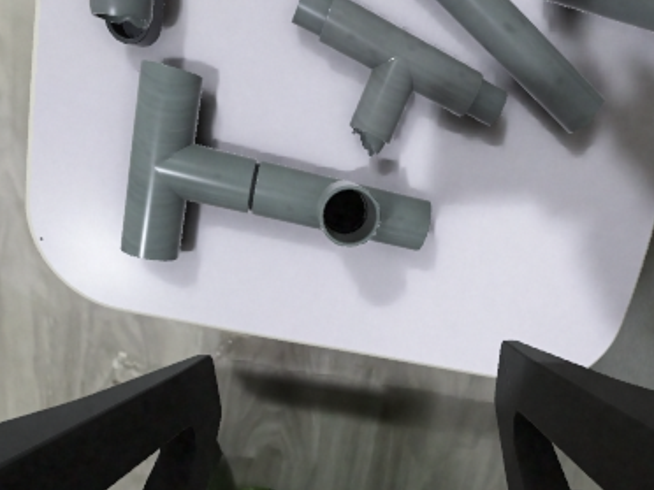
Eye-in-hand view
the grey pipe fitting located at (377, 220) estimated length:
10.1cm.
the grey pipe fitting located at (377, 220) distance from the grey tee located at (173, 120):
12.0cm.
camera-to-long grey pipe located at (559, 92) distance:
31.9cm.
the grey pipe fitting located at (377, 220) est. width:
3.2cm.
